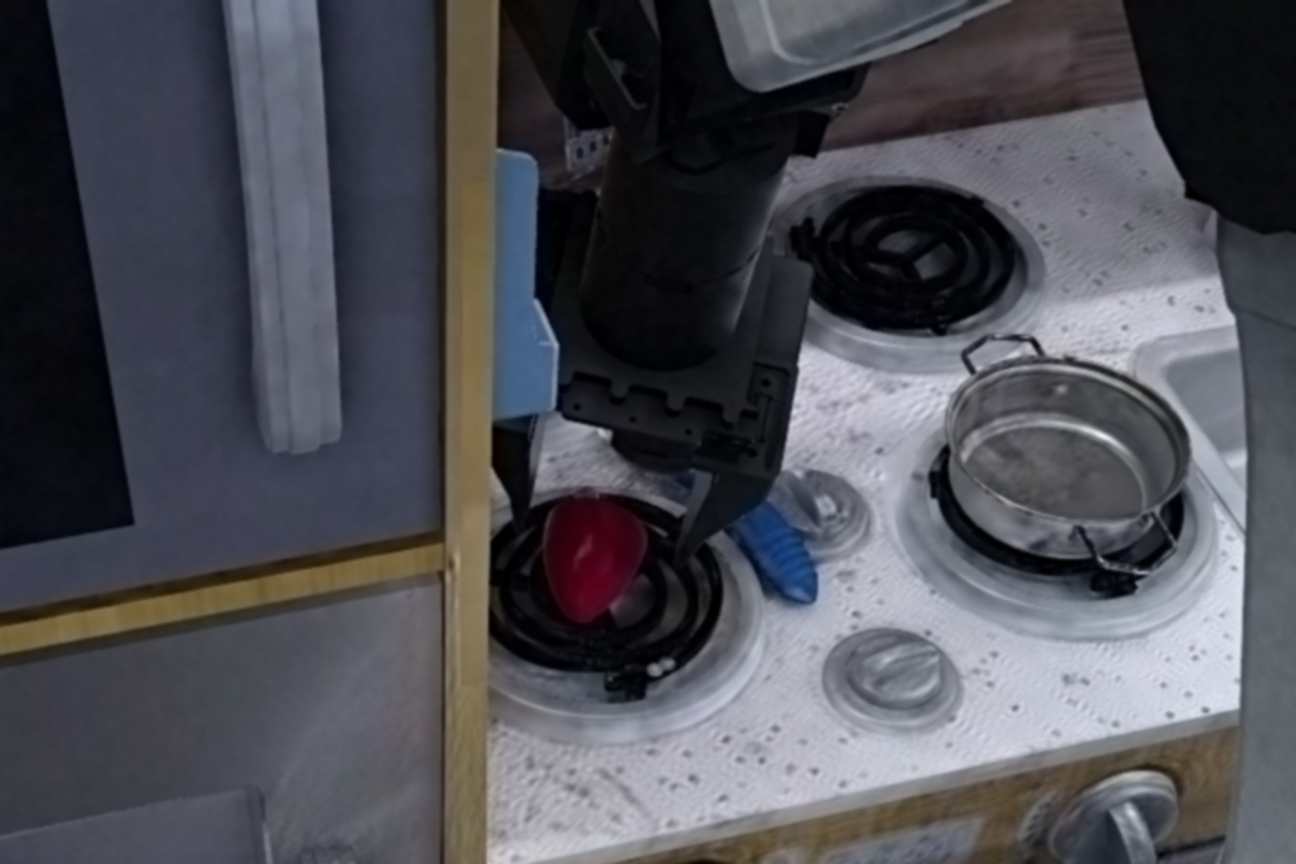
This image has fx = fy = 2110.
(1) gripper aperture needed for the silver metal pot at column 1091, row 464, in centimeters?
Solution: 9.8
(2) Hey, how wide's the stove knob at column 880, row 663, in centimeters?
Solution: 3.6
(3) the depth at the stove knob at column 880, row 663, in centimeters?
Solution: 81.7
